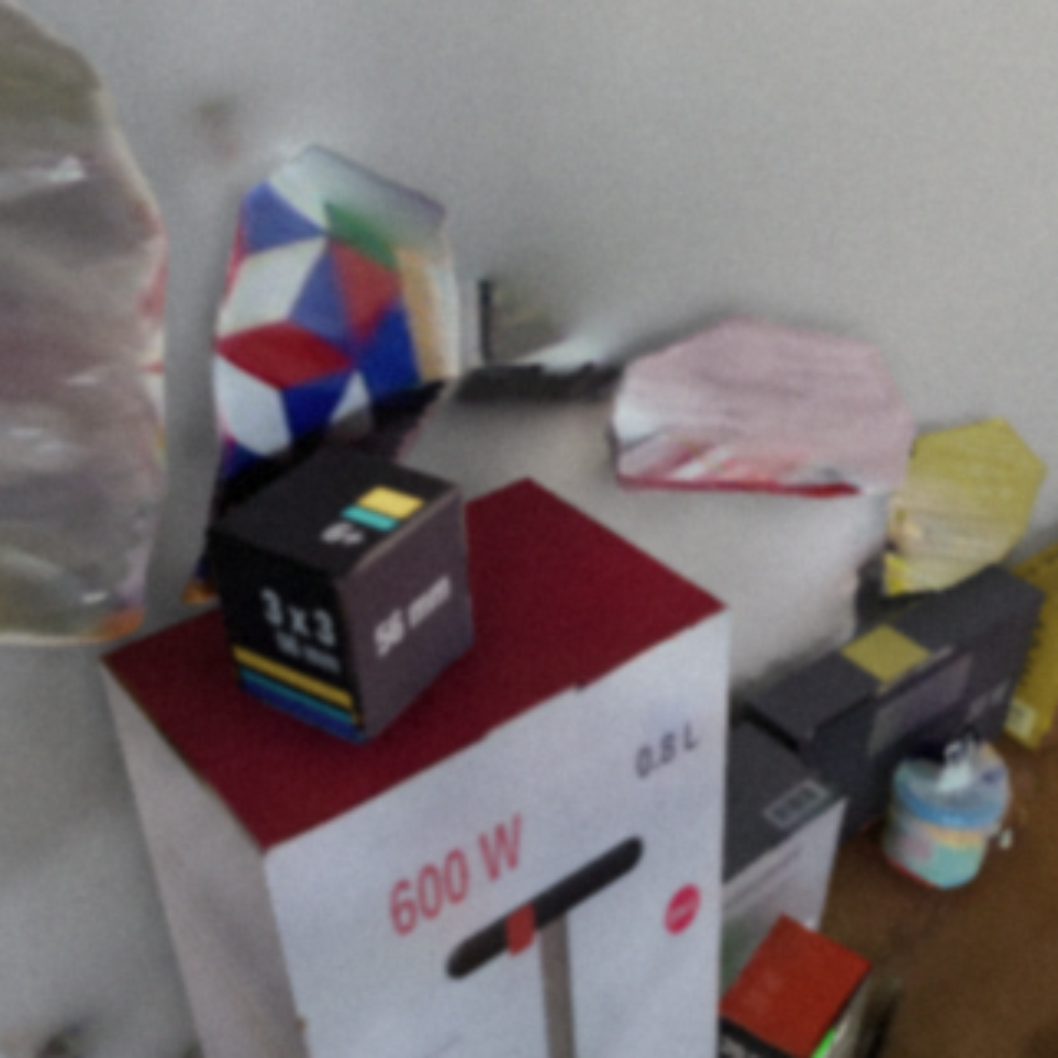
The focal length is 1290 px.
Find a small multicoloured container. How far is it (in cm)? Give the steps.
Pixel: (944, 812)
Edge pixels: (906, 751), (981, 863)
Span in pixels = sqrt((981 - 906)**2 + (863 - 751)**2) = 135 px
Real span ~ 8.2 cm
Depth = focal length * real span / span in pixels = 1290 * 8.2 / 135 = 78.4 cm
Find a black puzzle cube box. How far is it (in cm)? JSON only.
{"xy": [324, 568], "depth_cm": 37.5}
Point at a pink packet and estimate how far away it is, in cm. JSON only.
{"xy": [674, 433], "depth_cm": 58.2}
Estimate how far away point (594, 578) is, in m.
0.48
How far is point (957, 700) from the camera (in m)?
0.82
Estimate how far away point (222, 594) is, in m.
0.41
